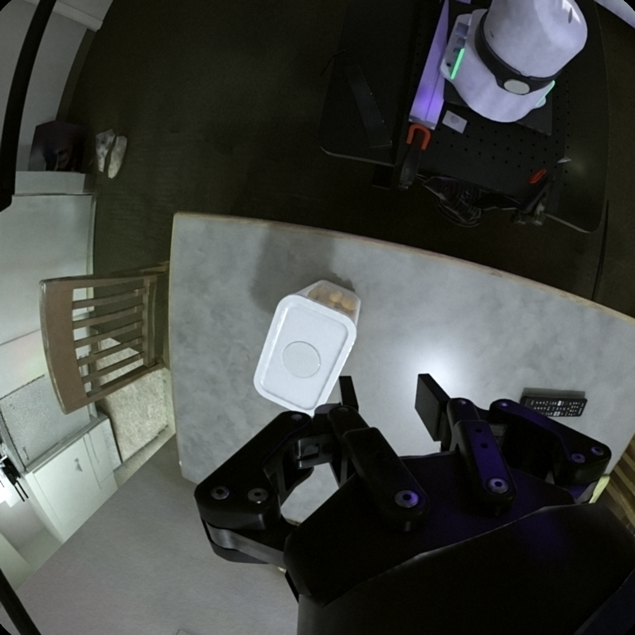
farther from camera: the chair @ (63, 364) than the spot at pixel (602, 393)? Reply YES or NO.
YES.

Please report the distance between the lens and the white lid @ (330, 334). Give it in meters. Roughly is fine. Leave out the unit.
0.37

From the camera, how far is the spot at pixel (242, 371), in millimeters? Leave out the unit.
611

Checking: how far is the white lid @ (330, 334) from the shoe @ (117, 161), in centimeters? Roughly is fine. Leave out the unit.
174

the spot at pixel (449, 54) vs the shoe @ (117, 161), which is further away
shoe @ (117, 161)

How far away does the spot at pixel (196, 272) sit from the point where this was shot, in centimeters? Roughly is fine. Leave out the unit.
57

